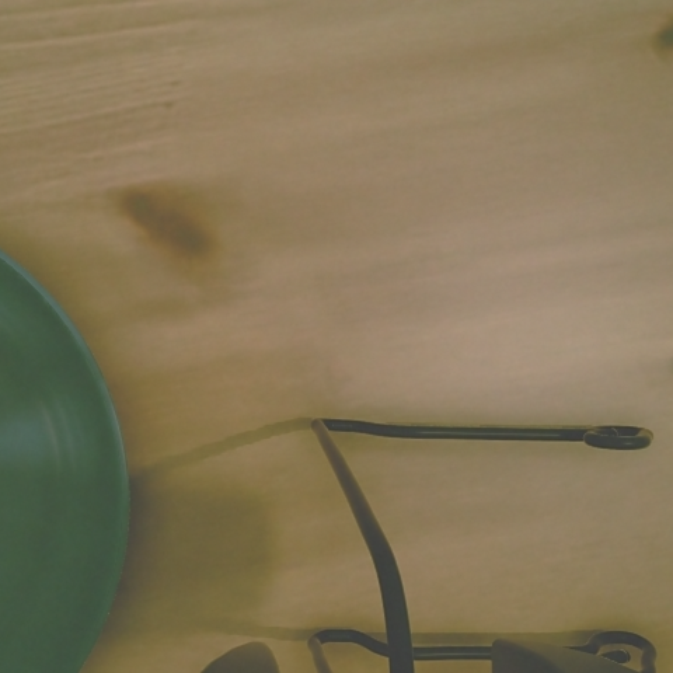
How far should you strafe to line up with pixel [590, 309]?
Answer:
Right: 10cm
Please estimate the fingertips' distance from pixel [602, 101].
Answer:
22cm
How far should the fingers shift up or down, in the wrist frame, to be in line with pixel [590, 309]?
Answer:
Up: 8cm
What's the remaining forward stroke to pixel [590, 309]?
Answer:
12cm
